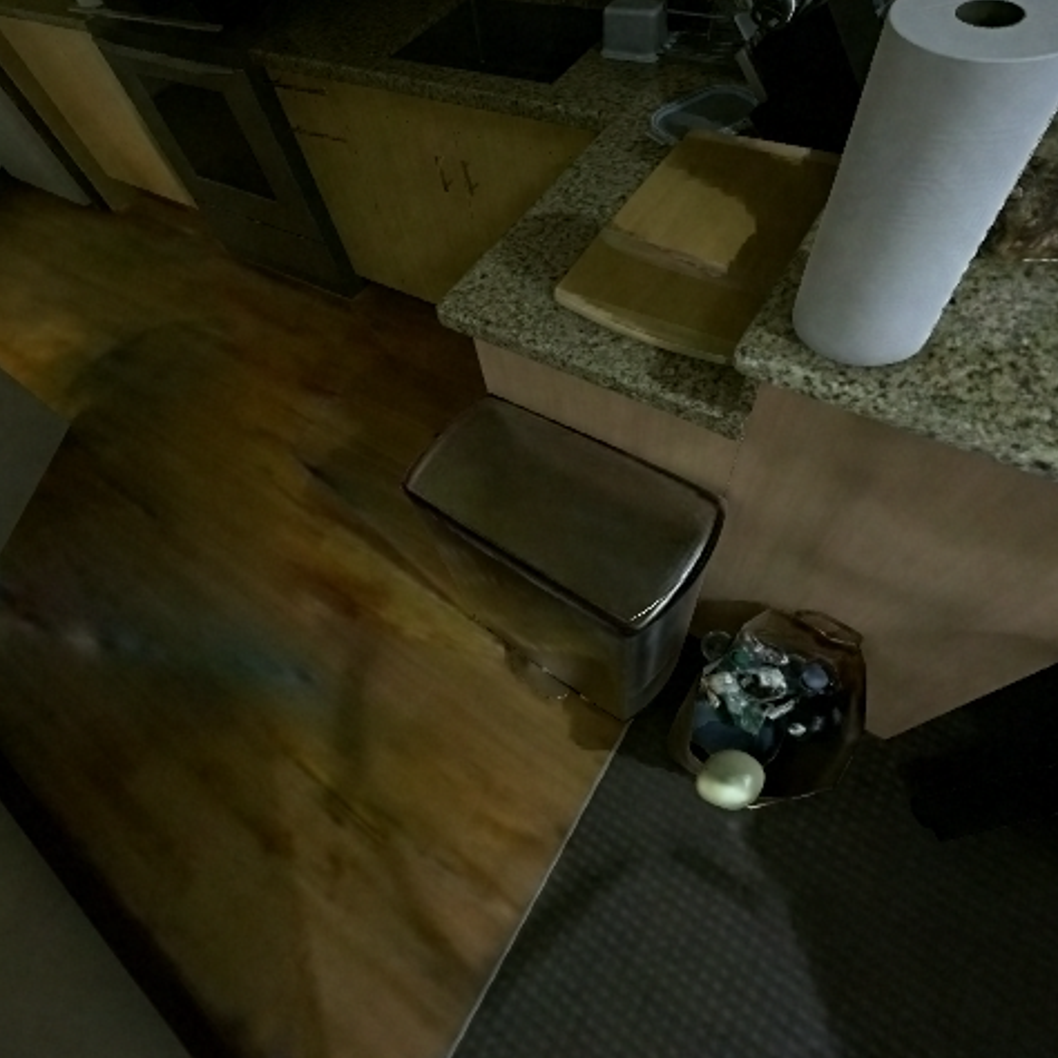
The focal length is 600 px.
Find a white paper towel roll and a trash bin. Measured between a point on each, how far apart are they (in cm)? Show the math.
White paper towel roll: pixel (934, 164), depth ≈ 44.2 cm
Trash bin: pixel (510, 507), depth ≈ 94.5 cm
Difference in the image plane ≈ 42.2 cm
Depth difference = 94.5 - 44.2 = 50.3 cm
Distance = √(difference in the image plane² + depth difference²) = √(42.2² + 50.3²) = 65.7 cm
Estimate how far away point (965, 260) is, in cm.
51.3
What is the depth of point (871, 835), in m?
1.181
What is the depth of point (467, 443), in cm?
102.8
